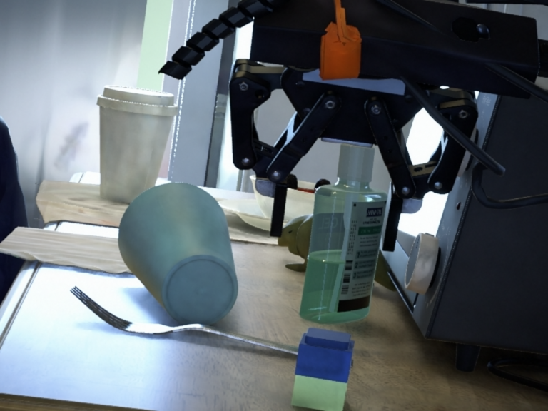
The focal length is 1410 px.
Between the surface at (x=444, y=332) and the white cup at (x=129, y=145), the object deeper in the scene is the white cup at (x=129, y=145).
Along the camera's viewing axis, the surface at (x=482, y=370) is 1.010 m out.
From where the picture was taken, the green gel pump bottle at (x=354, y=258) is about 1.091 m away.
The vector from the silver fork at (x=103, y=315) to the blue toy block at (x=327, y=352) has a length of 0.204 m.
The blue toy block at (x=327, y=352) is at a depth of 0.843 m.
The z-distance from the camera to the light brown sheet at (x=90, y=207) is 1.472 m.
